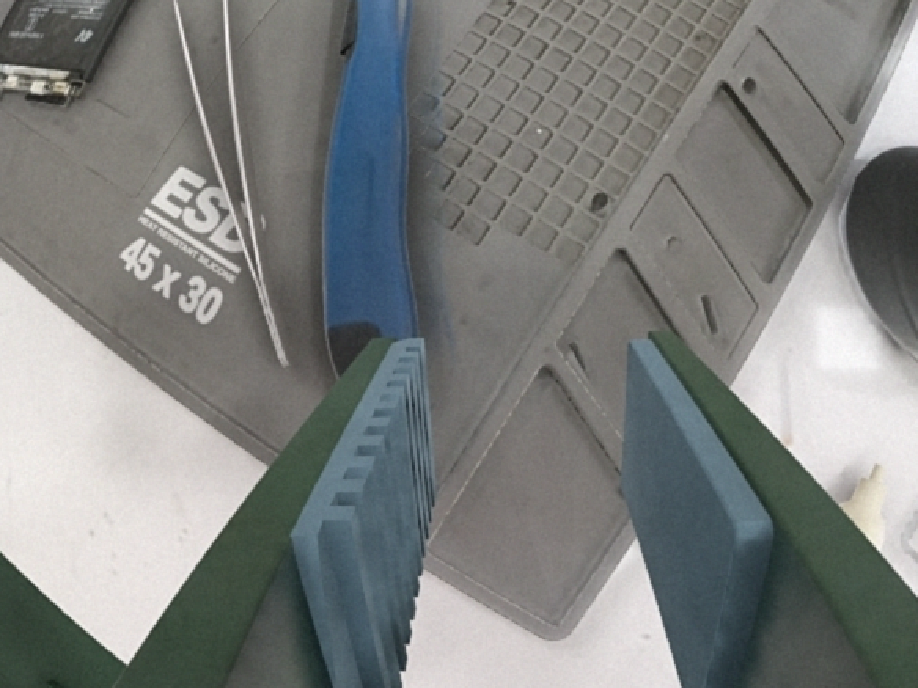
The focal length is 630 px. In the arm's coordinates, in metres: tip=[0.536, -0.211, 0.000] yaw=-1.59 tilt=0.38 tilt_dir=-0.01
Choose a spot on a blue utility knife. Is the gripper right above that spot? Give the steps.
Blue utility knife: pixel (373, 71)
Where the gripper would land: (519, 405)
Offset right in the image ≈ -0.037 m
Offset up in the image ≈ 0.087 m
Image right, in the arm's axes = (cos(yaw), sin(yaw)) = (cos(-1.59), sin(-1.59)) = (-0.019, -1.000)
Image up, in the arm's axes = (-sin(yaw), cos(yaw)) = (1.000, -0.019)
Move = offset right · image right + offset up · image up = -0.037 · (-0.019, -1.000) + 0.087 · (1.000, -0.019) = (0.088, 0.035) m
New position = tip + move = (0.536, -0.211) + (0.088, 0.035) = (0.624, -0.176) m
Length of the move = √(0.088² + 0.035²) = 0.095 m
Lined up (within 0.02 m)? 0.095 ≥ 0.02, so no
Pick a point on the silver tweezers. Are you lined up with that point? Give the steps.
Silver tweezers: pixel (241, 135)
Where the gripper would land: (519, 405)
Offset right in the image ≈ -0.075 m
Offset up in the image ≈ 0.076 m
Image right, in the arm's axes = (cos(yaw), sin(yaw)) = (cos(-1.59), sin(-1.59)) = (-0.019, -1.000)
Image up, in the arm's axes = (-sin(yaw), cos(yaw)) = (1.000, -0.019)
Move = offset right · image right + offset up · image up = -0.075 · (-0.019, -1.000) + 0.076 · (1.000, -0.019) = (0.077, 0.074) m
New position = tip + move = (0.536, -0.211) + (0.077, 0.074) = (0.613, -0.137) m
Length of the move = √(0.077² + 0.074²) = 0.107 m
Lined up (within 0.02 m)? 0.107 ≥ 0.02, so no
